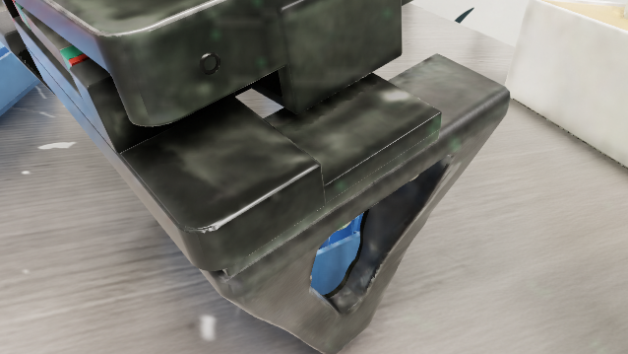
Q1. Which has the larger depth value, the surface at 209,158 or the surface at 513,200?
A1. That's the surface at 513,200.

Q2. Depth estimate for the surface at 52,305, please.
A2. The depth is 14.4 cm.

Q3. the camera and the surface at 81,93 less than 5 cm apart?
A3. Nope.

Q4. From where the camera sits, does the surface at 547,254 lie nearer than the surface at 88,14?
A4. Nope.

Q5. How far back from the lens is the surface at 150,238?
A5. The camera is 17.3 cm from the surface at 150,238.

